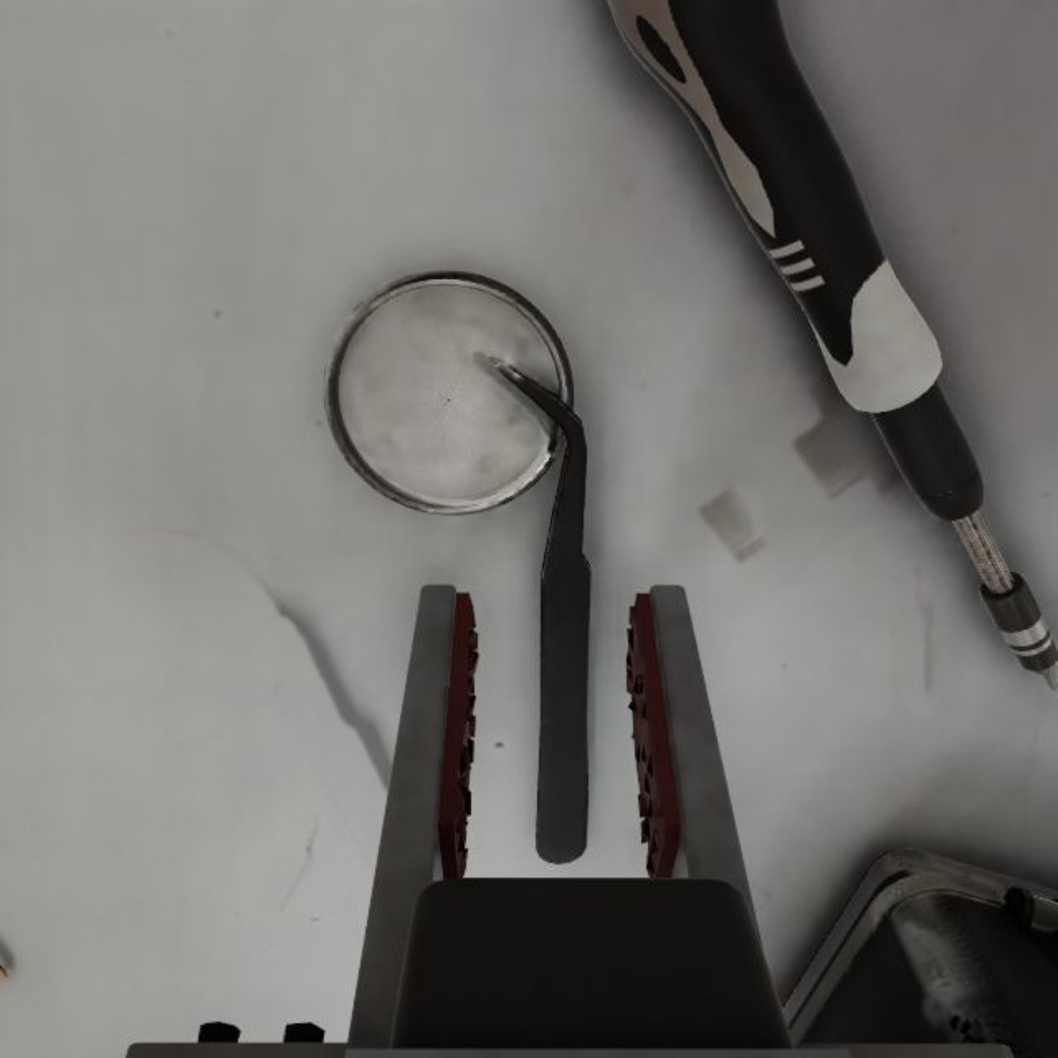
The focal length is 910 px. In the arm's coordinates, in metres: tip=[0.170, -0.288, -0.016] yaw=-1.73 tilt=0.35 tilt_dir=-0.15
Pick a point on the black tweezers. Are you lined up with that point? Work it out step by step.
Black tweezers: at (561, 675)
Spot straight below the gripper: (550, 593)
Gap right in the picture ≈ 0.002 m
Gap up in the picture ≈ -0.017 m
Picture right, in the arm's axes = (cos(yaw), sin(yaw)) = (cos(-1.73), sin(-1.73)) = (-0.159, -0.987)
Picture up, in the arm's axes = (-sin(yaw), cos(yaw)) = (0.987, -0.159)
Move = gap right × picture right + gap up × picture up = 0.002 × (-0.159, -0.987) + (-0.017) × (0.987, -0.159) = (-0.017, 0.001) m
Goal = tip + move = (0.170, -0.288) + (-0.017, 0.001) = (0.153, -0.287) m
Distance to move = √((-0.017)² + 0.001²) = 0.017 m
Lined up (within 0.02 m)? 0.017 < 0.02, so yes
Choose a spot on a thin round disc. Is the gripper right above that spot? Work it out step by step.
Thin round disc: at (397, 428)
Spot straight below the gripper: (550, 593)
Gap right in the picture ≈ -0.025 m
Gap up in the picture ≈ 0.027 m
Picture right, in the arm's axes = (cos(yaw), sin(yaw)) = (cos(-1.73), sin(-1.73)) = (-0.159, -0.987)
Picture up, in the arm's axes = (-sin(yaw), cos(yaw)) = (0.987, -0.159)
Move = gap right × picture right + gap up × picture up = -0.025 × (-0.159, -0.987) + 0.027 × (0.987, -0.159) = (0.031, 0.020) m
Goal = tip + move = (0.170, -0.288) + (0.031, 0.020) = (0.201, -0.268) m
Distance to move = √(0.031² + 0.020²) = 0.037 m
Lined up (within 0.02 m)? 0.037 ≥ 0.02, so no
